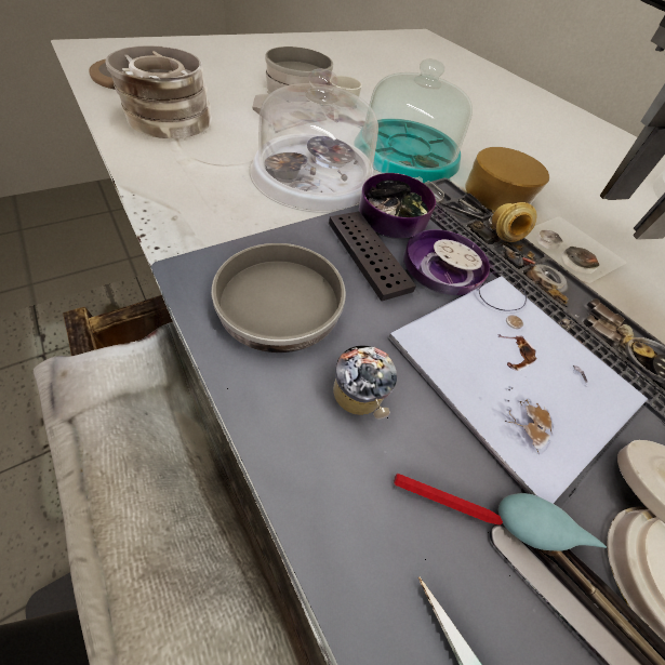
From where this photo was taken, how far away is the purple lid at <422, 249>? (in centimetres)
22.2
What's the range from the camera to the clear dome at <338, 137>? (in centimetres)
21.0
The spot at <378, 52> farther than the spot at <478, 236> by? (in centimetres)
22.2
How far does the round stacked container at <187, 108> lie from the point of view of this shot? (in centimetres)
25.9
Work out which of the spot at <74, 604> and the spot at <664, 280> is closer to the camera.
spot at <664, 280>
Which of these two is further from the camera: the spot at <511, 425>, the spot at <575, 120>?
spot at <575, 120>
